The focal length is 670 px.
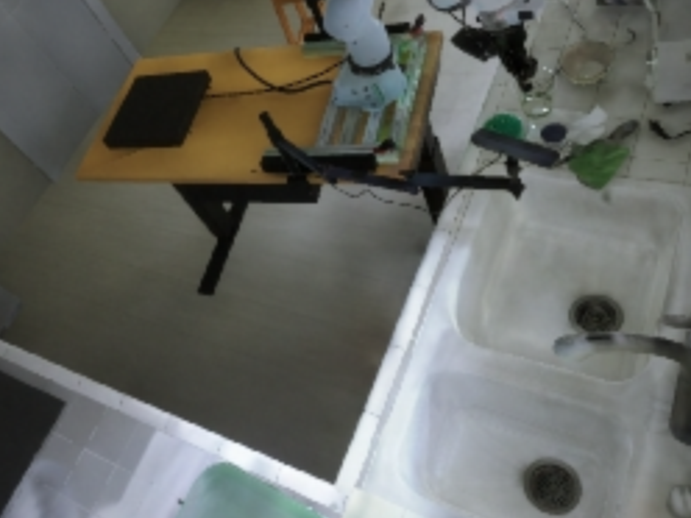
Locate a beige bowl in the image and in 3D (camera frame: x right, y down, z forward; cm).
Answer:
[575,57], at (57.9, -52.1, 174.0)

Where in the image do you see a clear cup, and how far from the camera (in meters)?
[541, 84], 1.509 meters

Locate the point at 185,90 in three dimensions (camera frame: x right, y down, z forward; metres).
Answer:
(-0.566, -0.594, 2.253)

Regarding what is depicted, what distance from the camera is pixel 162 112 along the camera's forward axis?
2226 millimetres

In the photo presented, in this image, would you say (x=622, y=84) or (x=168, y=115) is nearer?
(x=622, y=84)

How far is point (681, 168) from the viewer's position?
5.027 feet

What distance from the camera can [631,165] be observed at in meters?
1.571

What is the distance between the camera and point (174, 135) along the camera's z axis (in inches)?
84.43

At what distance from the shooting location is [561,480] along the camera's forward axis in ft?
4.938

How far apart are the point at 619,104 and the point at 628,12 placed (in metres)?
0.322

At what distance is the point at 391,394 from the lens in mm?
1460

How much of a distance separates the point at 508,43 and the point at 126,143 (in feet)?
4.498

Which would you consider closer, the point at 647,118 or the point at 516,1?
the point at 516,1

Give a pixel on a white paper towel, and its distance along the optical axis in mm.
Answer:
(578,126), 1609 mm

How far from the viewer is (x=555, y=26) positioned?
185.7 cm

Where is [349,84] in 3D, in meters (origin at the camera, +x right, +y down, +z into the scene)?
(0.007, -0.508, 1.910)

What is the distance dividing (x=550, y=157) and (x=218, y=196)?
1.469 meters

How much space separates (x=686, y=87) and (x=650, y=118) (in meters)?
0.095

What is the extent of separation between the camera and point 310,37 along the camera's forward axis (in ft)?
7.194

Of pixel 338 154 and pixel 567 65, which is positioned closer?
pixel 567 65
